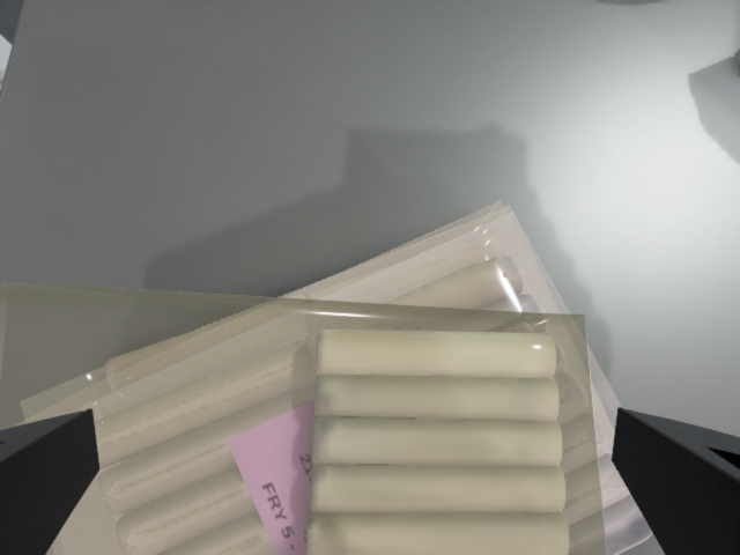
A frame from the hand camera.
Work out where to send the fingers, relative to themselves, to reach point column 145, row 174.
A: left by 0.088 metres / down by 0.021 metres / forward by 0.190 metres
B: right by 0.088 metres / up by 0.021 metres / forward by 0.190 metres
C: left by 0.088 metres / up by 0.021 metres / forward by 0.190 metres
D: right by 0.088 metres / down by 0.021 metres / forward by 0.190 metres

C: left by 0.088 metres / up by 0.021 metres / forward by 0.190 metres

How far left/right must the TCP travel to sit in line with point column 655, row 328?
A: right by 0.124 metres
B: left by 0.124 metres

A: right by 0.124 metres

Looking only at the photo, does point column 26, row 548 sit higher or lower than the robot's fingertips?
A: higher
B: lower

B: lower

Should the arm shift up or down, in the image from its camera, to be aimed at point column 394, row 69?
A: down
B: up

B: up

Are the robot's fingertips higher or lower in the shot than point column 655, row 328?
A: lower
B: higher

A: lower

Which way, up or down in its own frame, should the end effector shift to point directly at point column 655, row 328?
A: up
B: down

B: down

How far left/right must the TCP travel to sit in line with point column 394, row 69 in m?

right by 0.018 metres

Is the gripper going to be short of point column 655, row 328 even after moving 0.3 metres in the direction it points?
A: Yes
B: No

B: No

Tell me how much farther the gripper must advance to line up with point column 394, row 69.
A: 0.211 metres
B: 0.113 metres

A: 0.211 metres

